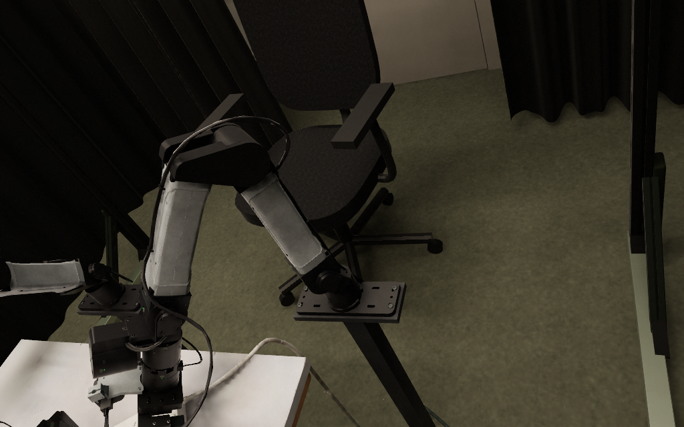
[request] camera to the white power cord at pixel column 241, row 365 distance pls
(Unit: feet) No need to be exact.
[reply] 3
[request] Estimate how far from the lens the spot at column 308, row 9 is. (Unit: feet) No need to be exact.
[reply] 5
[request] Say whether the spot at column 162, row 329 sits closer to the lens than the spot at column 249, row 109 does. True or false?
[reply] True.
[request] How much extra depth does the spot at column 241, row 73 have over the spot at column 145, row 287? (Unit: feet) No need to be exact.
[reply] 5
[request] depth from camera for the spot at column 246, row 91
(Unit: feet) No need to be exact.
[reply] 8
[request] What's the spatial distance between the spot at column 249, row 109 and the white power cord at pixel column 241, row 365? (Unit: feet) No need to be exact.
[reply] 6
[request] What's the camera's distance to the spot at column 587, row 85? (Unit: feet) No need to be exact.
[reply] 6
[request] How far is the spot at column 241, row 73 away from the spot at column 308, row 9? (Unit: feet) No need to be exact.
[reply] 3
